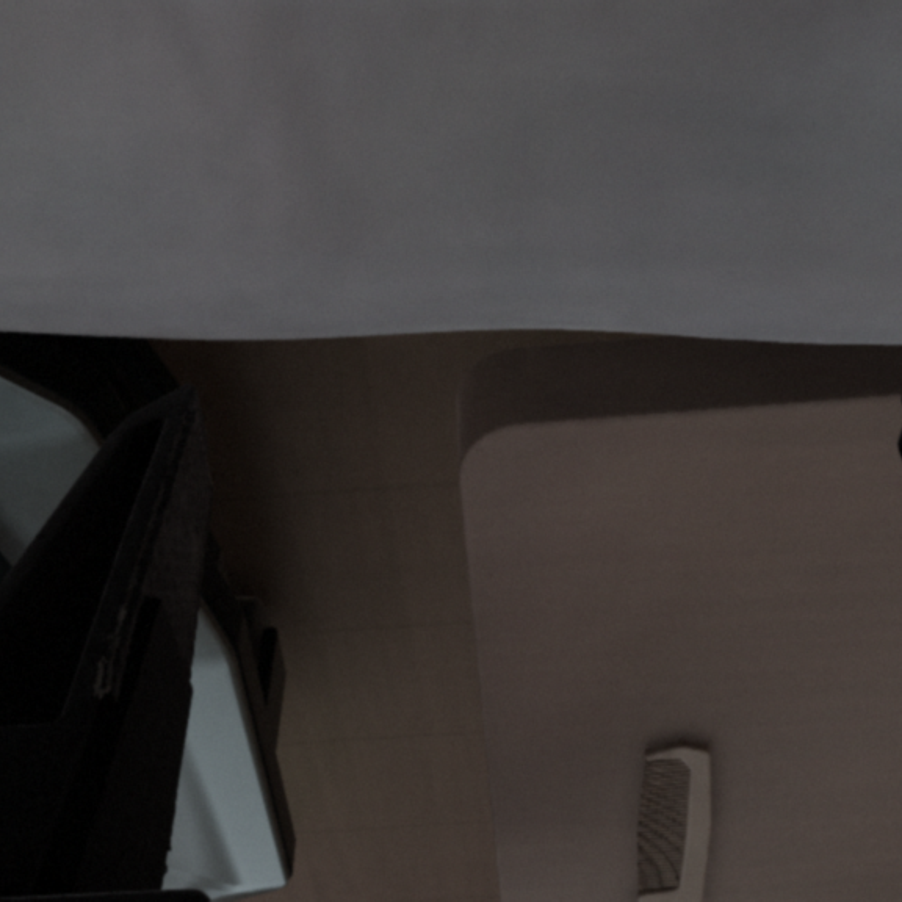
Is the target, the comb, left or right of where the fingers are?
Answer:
right
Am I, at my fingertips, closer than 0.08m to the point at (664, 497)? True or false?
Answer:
false
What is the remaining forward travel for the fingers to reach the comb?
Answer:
0.107m
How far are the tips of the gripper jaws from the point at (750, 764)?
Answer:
0.293m
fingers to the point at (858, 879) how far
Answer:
0.387m
